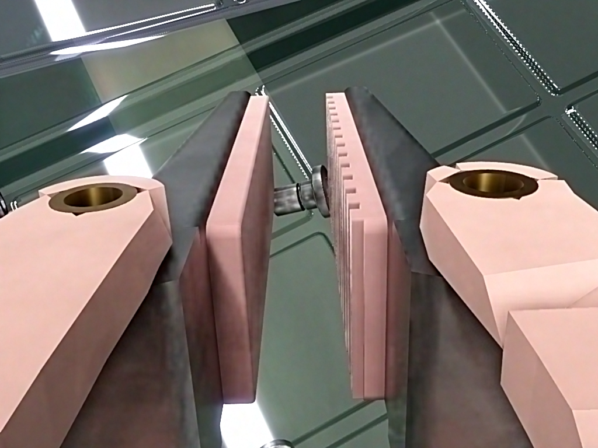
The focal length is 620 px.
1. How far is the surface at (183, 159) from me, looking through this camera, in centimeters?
Its depth is about 6.9 cm.
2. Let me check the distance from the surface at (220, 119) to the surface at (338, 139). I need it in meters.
0.018 m or so.
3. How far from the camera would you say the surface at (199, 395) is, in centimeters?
4.8 cm.
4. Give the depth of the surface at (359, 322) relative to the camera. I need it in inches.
2.3 in from the camera.
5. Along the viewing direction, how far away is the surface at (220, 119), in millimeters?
The camera is 86 mm from the surface at (220, 119).
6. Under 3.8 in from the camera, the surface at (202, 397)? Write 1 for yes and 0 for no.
1
